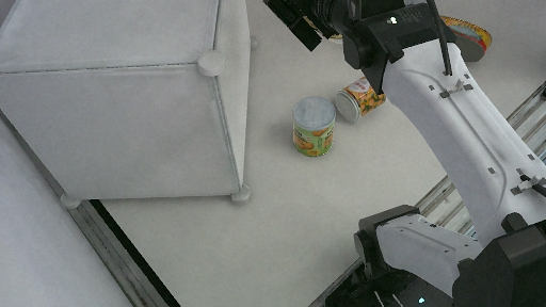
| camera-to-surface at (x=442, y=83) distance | 0.372m |
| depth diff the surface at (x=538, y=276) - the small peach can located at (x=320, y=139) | -0.508m |
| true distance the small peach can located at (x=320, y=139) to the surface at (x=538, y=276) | 0.527m |
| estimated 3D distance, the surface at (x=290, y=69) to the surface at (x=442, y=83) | 0.634m |
